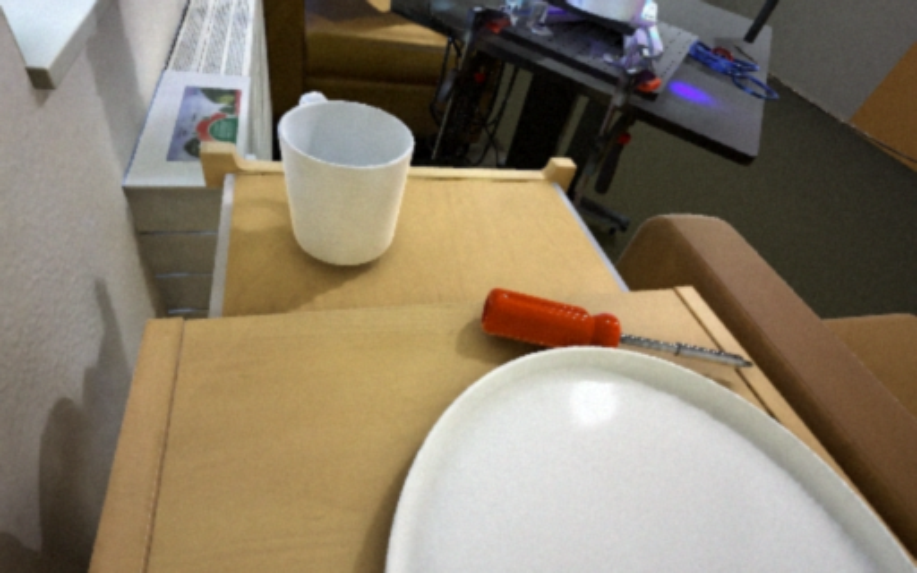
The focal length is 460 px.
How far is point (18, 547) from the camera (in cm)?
30.0
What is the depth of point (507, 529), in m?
0.216
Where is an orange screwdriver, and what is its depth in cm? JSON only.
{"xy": [561, 328], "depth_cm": 29.0}
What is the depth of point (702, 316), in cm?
36.3
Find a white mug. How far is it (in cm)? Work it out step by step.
Pixel: (319, 151)
Edges: (317, 259), (354, 102)
Size in pixels = sqrt((354 - 317)^2 + (259 - 102)^2) = 161 px
Real size: about 12.4 cm
Depth = focal length * real size / size in pixels = 460 * 12.4 / 161 = 35.4 cm
